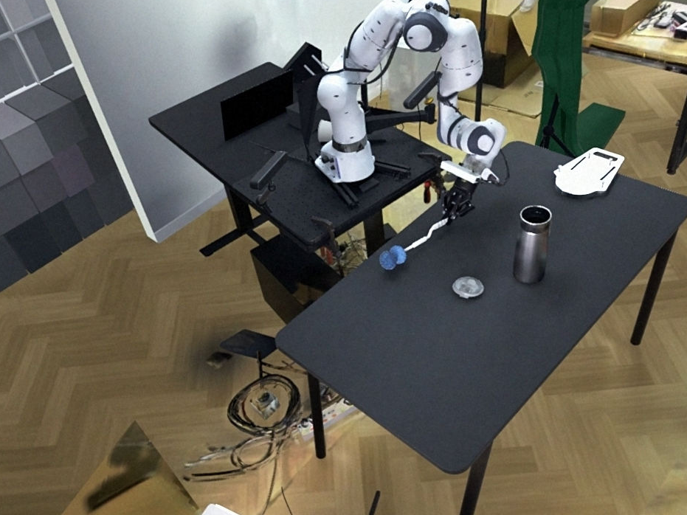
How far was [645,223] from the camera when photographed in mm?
2037

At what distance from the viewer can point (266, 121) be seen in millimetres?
2613

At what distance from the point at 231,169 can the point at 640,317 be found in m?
1.646

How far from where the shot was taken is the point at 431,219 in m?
2.175

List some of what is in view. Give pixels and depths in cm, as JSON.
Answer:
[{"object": "black rectangular panel", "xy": [254, 99], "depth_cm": 248.9}, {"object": "white mounting plate", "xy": [578, 174], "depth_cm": 222.3}, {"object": "thermos", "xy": [523, 263], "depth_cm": 185.3}]

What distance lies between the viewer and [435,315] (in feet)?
6.073

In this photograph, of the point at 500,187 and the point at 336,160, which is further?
the point at 500,187

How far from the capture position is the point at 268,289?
9.229 ft

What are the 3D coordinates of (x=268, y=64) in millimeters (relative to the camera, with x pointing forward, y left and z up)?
(2999, 354, 912)

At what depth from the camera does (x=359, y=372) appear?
1.729 m

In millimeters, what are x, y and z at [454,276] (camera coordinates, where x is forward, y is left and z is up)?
(1961, -346, -59)

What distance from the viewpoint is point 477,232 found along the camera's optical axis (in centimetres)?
209.9

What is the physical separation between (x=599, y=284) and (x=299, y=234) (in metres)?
0.920

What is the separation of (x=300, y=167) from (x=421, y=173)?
448 millimetres

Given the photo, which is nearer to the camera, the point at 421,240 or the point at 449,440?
the point at 449,440

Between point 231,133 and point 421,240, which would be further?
point 231,133

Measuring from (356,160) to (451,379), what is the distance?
82.7cm

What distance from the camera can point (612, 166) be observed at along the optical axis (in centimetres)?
223.4
